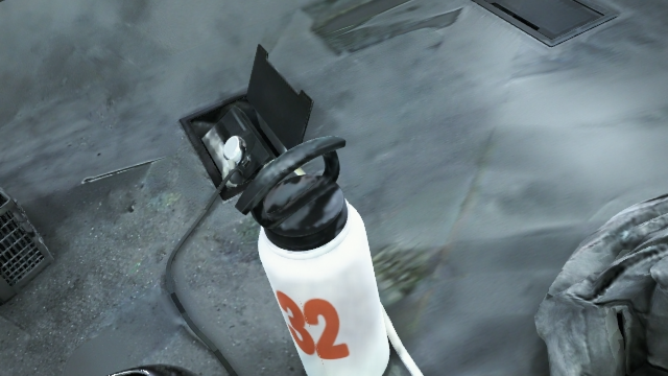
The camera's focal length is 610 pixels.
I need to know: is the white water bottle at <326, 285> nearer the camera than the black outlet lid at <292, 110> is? Yep
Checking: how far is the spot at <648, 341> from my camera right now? 57.7 cm
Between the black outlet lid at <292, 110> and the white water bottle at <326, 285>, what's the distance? 44.9 cm
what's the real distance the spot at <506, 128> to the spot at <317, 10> 50.4 cm
